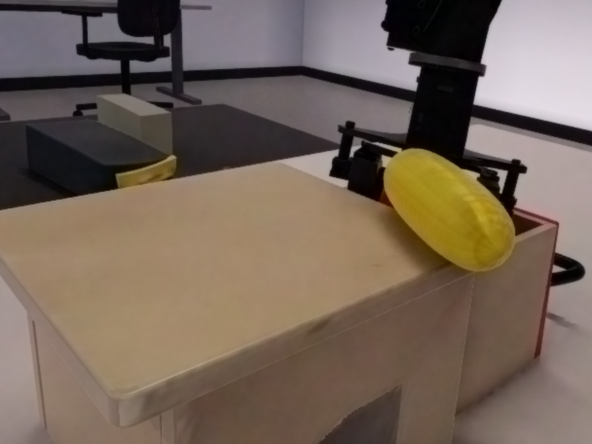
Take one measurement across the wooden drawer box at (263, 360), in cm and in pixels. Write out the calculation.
True span ≈ 18.9 cm
Edges: (38, 402), (467, 324)
Apparent span = √((467 - 38)² + (402 - 324)²) = 436 px
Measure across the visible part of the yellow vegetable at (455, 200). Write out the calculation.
True span ≈ 3.1 cm
Edges: (422, 239), (474, 179)
Apparent span = √((474 - 422)² + (239 - 179)²) = 79 px
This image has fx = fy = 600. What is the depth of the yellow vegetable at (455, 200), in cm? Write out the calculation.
Depth = focal length × true span / apparent span = 600 × 3.1 / 79 = 23.5 cm
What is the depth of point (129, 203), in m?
0.270
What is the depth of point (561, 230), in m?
0.562
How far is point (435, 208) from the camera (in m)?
0.220
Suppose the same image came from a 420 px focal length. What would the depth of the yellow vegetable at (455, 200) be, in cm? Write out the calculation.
Depth = focal length × true span / apparent span = 420 × 3.1 / 79 = 16.5 cm
